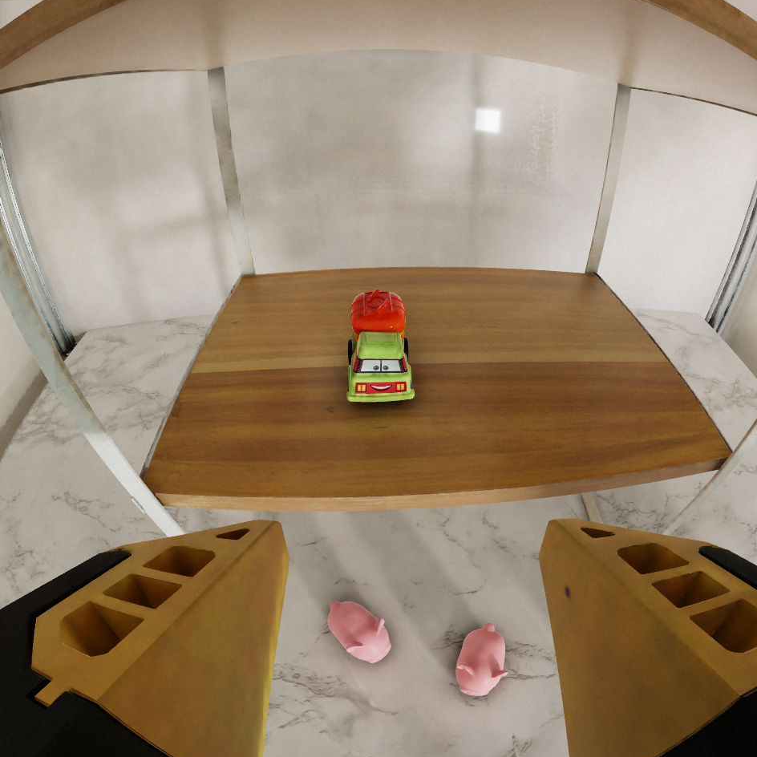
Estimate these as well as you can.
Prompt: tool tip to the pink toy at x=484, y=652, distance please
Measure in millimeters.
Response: 189 millimeters.

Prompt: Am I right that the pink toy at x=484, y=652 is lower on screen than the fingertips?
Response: Yes.

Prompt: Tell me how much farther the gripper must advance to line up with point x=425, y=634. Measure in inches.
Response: 3.5 inches.

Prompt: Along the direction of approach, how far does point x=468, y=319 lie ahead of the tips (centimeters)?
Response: 17.2 centimeters.

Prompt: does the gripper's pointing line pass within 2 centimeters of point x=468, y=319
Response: No.

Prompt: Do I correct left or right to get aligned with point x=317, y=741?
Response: Left.

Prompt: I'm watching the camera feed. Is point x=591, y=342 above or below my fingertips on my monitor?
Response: Above.

